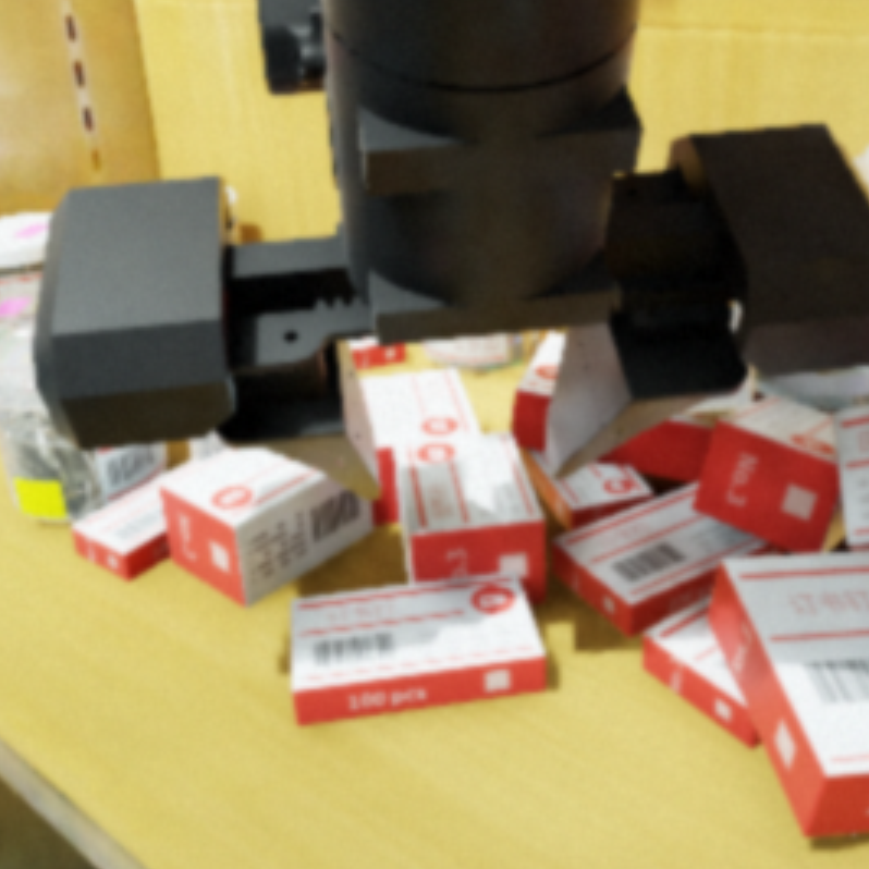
Question: How much does the slim white box @ (472,648) measure along its longest side (m)? Roughly is fine. Digits only.
Answer: 0.06

